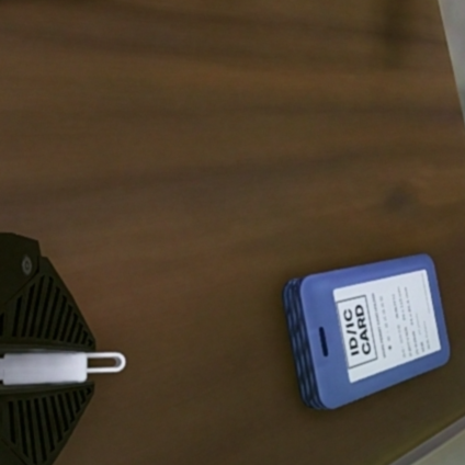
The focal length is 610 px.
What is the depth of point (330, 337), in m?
0.309
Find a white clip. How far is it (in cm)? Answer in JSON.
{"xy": [41, 365], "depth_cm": 18.7}
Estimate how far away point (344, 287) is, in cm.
32.1
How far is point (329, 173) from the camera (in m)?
0.346
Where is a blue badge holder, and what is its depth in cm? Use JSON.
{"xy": [396, 297], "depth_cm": 34.6}
